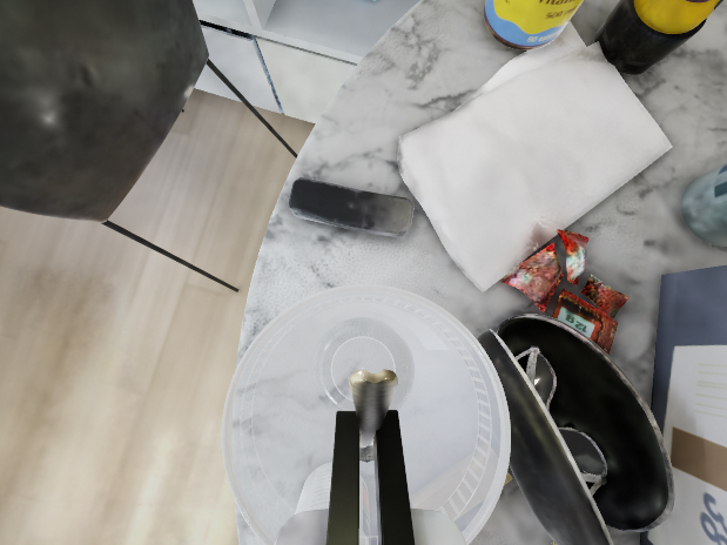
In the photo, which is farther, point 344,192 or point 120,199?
point 120,199

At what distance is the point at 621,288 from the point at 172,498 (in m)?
1.224

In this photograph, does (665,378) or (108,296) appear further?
(108,296)

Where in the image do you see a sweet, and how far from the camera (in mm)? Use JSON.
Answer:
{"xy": [613, 302], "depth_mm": 262}

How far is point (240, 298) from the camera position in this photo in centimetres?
101.2

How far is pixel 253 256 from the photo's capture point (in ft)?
3.381

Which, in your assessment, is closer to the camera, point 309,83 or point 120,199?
point 120,199

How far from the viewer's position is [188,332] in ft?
3.264

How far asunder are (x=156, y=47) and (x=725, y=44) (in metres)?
0.701

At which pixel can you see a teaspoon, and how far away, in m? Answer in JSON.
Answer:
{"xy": [375, 389], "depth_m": 0.050}

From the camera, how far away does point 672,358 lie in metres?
0.253

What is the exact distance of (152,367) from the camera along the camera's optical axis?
979 millimetres

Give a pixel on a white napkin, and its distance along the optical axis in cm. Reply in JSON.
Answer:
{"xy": [482, 193], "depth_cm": 28.0}

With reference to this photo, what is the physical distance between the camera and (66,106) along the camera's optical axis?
389 millimetres

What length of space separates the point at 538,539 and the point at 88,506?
4.155 feet

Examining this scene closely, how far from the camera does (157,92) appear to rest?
1.719ft

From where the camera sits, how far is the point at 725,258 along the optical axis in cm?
28.1

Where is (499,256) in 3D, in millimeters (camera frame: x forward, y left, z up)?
(275, -118, 14)

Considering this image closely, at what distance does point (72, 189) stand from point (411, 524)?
624 millimetres

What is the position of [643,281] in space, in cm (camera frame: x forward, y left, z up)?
(27.7, -24.4, -0.7)
